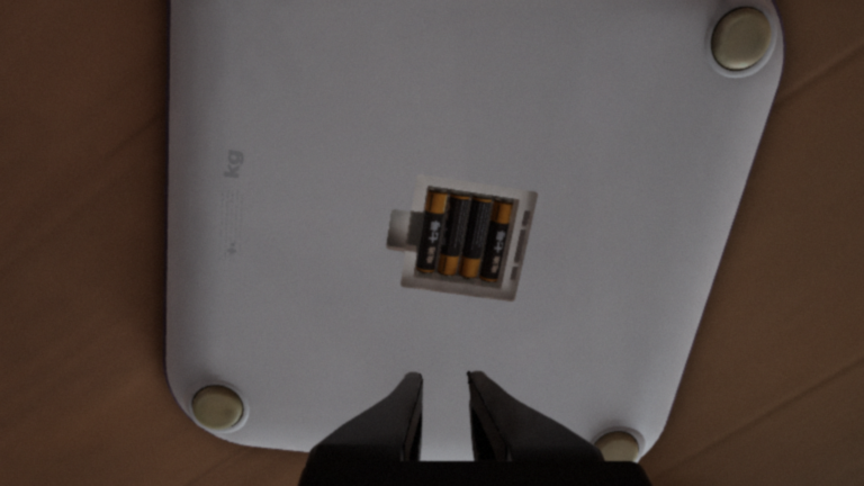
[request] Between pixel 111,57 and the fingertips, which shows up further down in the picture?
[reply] the fingertips
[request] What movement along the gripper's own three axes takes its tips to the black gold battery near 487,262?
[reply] right 0.024m, up 0.010m, forward 0.095m
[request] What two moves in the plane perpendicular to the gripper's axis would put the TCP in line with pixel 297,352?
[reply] left 0.076m, down 0.037m
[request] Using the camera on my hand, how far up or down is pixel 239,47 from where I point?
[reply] up 0.115m
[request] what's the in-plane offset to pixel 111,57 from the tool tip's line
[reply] left 0.159m, up 0.111m
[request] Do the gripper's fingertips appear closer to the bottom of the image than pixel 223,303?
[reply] yes
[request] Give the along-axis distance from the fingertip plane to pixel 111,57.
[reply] 0.108m
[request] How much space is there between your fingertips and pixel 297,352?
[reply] 0.120m
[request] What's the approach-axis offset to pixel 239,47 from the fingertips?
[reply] 0.089m
